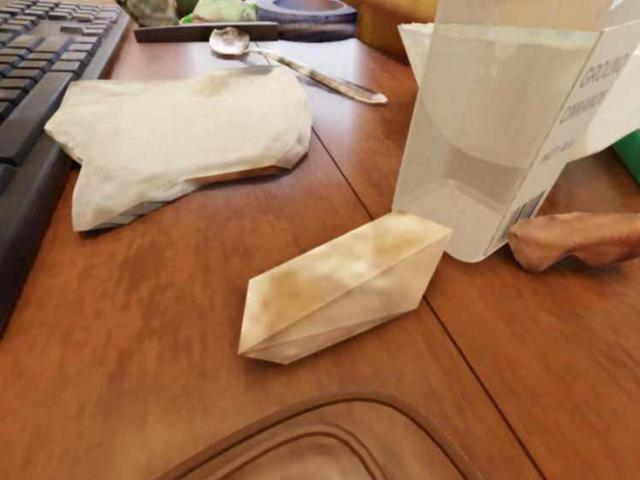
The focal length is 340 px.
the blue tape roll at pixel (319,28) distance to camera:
13.2 in.
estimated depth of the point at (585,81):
3.3 in.
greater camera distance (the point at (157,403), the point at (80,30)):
The point at (80,30).
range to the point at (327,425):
2.4 in.
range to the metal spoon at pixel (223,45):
12.5 in.
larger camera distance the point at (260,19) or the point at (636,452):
The point at (260,19).
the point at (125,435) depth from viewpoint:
3.3 in.
